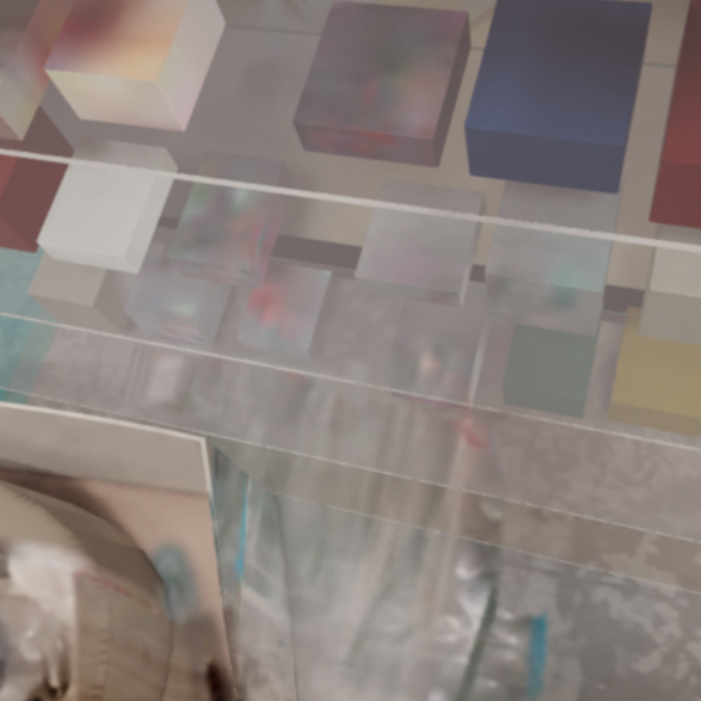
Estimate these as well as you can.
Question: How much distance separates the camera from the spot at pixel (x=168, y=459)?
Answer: Roughly 103.7cm.

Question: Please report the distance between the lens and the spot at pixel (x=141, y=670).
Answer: Roughly 107.3cm.

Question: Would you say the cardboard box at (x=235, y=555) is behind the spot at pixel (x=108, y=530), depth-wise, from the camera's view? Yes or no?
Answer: No.

